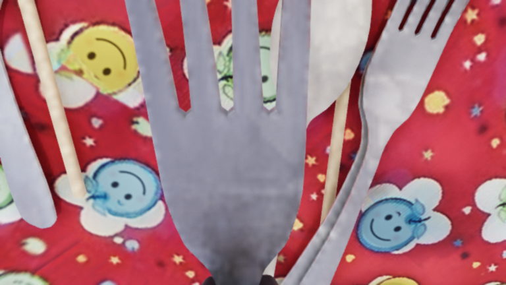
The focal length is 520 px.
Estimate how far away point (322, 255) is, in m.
0.211
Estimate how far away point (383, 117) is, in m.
0.185
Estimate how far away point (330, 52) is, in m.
0.170
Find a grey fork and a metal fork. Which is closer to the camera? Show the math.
Grey fork: pixel (393, 105), depth ≈ 18.5 cm
Metal fork: pixel (221, 181), depth ≈ 8.4 cm
Comparison: 8.4 < 18.5
Closer to the camera: metal fork
